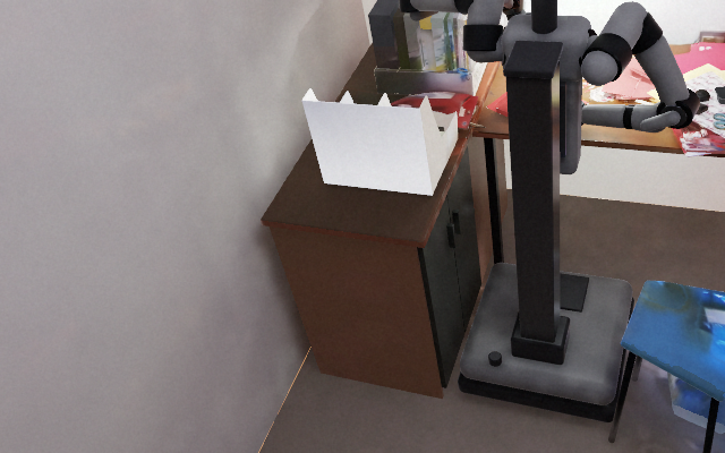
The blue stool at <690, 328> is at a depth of 2.04 m.
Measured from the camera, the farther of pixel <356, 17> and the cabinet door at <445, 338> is pixel <356, 17>.
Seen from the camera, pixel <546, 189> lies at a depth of 1.91 m.
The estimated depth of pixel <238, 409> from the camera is 2.39 m.
